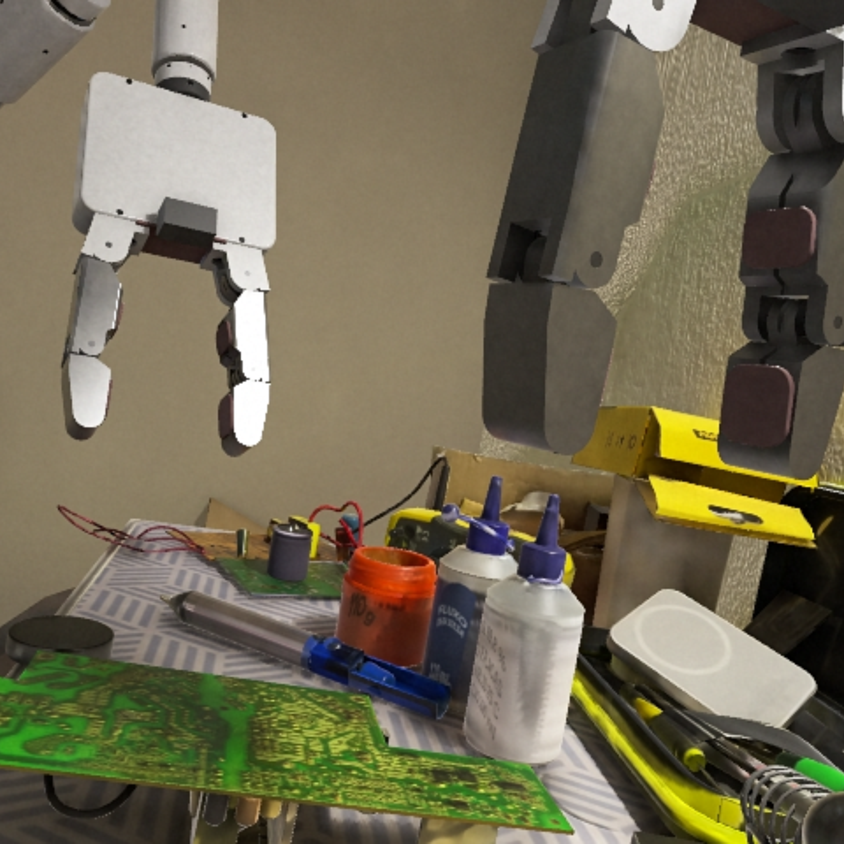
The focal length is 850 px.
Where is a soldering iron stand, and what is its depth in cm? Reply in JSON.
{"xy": [755, 830], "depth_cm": 29.7}
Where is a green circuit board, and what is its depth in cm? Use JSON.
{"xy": [74, 709], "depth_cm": 32.2}
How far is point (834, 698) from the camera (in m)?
0.540
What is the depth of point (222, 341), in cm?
66.5
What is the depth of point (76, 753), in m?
0.290
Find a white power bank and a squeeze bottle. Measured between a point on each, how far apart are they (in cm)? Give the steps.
White power bank: pixel (658, 640), depth: about 53.0 cm
Squeeze bottle: pixel (549, 632), depth: about 42.5 cm
Difference across the image: about 9.6 cm
Depth difference = 53.0 - 42.5 = 10.5 cm
Straight-line distance = sqrt(difference across the image^2 + depth difference^2) = sqrt(9.6^2 + 10.5^2) = 14.2 cm
